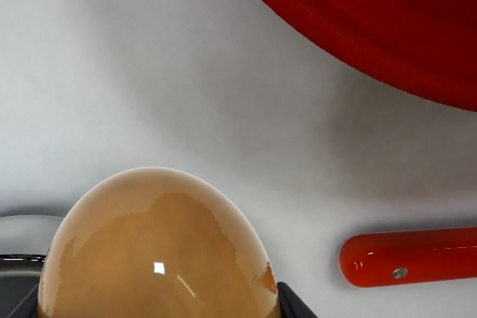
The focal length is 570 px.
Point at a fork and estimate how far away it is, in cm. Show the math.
Location: (412, 249)
Opposite edges: (409, 230), (412, 283)
Size in pixels = √((412 − 409)² + (283 − 230)²) = 53 px
Actual size ≈ 1.7 cm
Depth = focal length × actual size / size in pixels = 570 × 1.7 / 53 = 18.3 cm
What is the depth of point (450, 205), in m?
0.176
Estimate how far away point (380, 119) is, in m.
0.157
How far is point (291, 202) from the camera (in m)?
0.174
